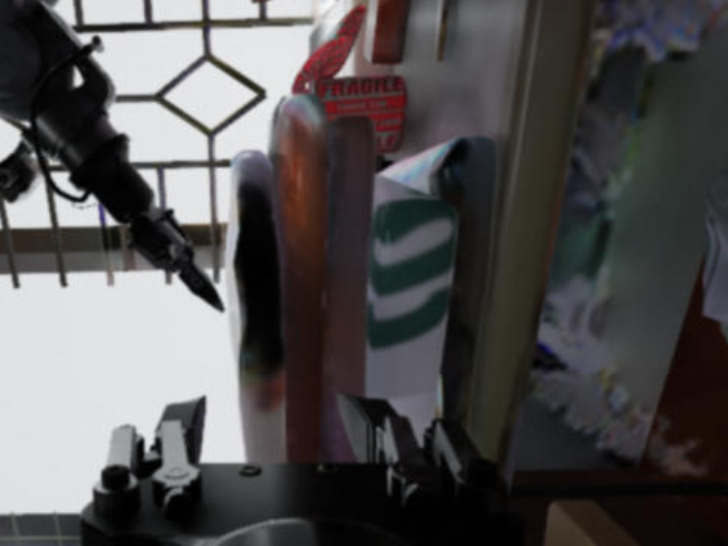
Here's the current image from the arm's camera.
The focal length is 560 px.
Operator: distance from camera to the spot at pixel x=357, y=229?
Robot: Maybe 32.2 cm.
Operator: Of the spot at pixel x=335, y=210 and the spot at pixel x=324, y=545, which sits deeper in the scene?
Robot: The spot at pixel x=335, y=210 is further.
Operator: What distance separates the spot at pixel x=407, y=365 from the camera?
Robot: Estimated at 35.1 cm.
Operator: If I'm looking through this camera, how far away is the spot at pixel x=395, y=364?
Robot: It's 35.0 cm away.
Operator: What is the distance between the camera and the spot at pixel x=386, y=184?
Robot: The camera is 39.9 cm from the spot at pixel x=386, y=184.
